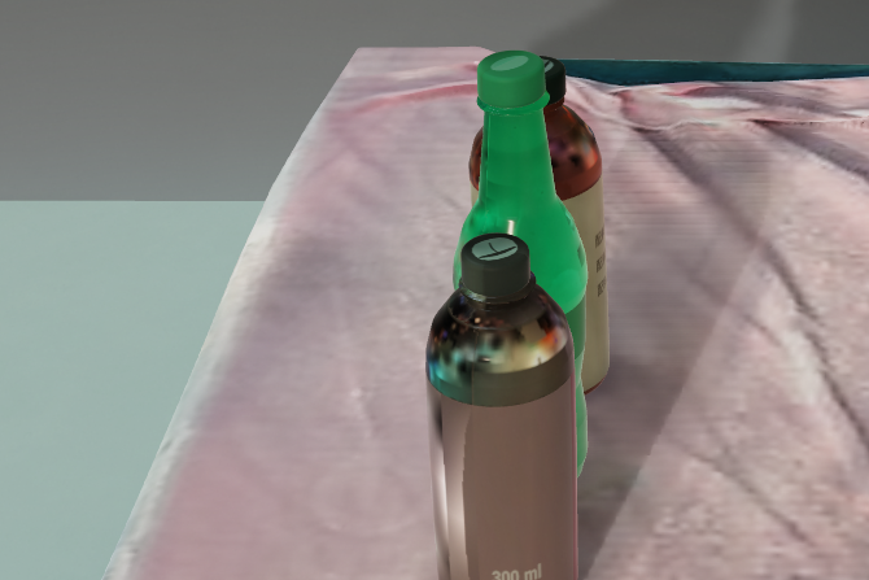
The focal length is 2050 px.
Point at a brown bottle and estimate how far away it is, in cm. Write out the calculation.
Position in the image: (497, 463)
Edges: (429, 453), (576, 447)
Size in pixels = √((576 − 429)² + (453 − 447)²) = 147 px
True size ≈ 6.5 cm
Distance from the camera = focal length × true size / size in pixels = 2050 × 6.5 / 147 = 90.6 cm
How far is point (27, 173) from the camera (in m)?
2.852
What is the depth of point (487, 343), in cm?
85.1
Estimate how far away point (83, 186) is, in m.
2.810
